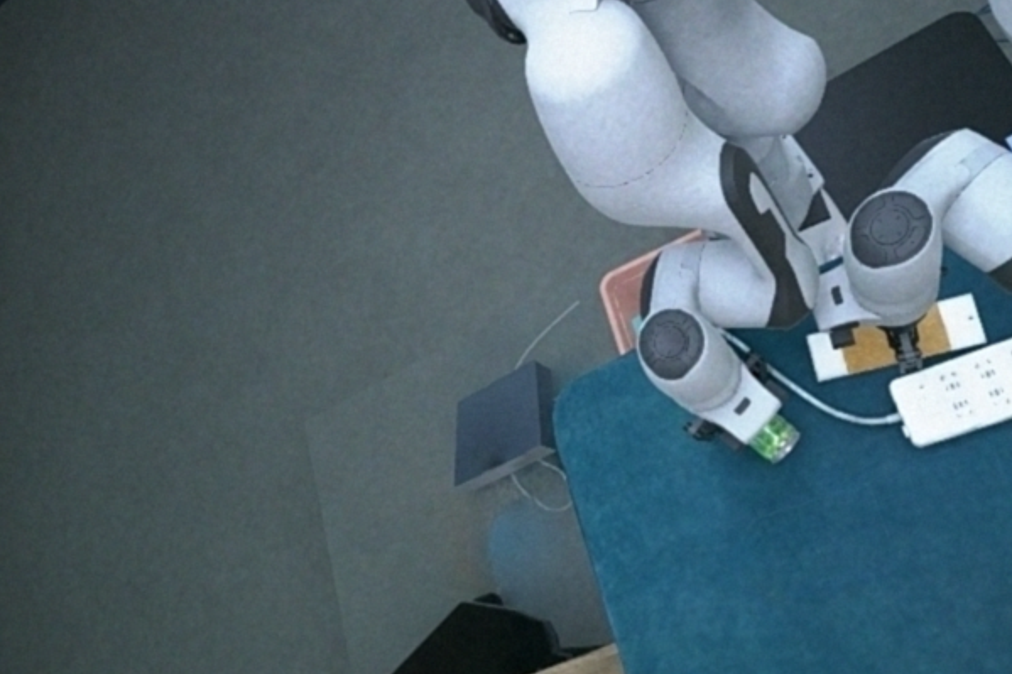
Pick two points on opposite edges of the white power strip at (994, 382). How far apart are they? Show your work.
Real size ≈ 9.2 cm
Opposite edges: (983, 348), (1006, 418)
Apparent size = √((1006 − 983)² + (418 − 348)²) = 74 px
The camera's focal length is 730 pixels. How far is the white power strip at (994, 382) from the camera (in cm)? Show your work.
Depth = focal length × real size ÷ apparent size = 730 × 9.2 ÷ 74 = 90.8 cm
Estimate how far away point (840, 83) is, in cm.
165.8
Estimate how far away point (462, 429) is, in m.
1.992
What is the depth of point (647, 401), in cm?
112.2
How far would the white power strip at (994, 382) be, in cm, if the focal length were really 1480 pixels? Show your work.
Depth = focal length × real size ÷ apparent size = 1480 × 9.2 ÷ 74 = 184.0 cm
